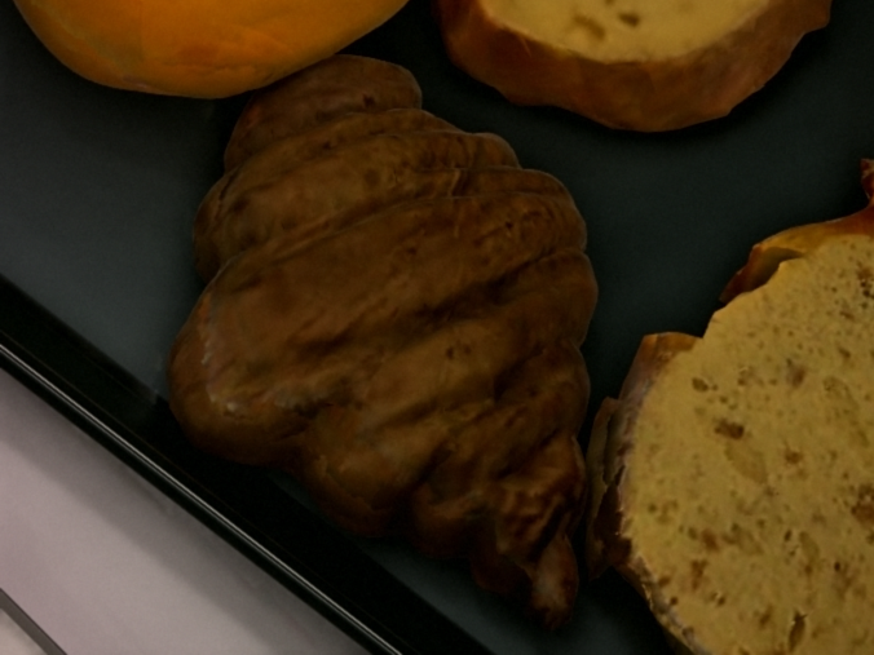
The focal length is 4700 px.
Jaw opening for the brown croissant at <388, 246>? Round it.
8 cm

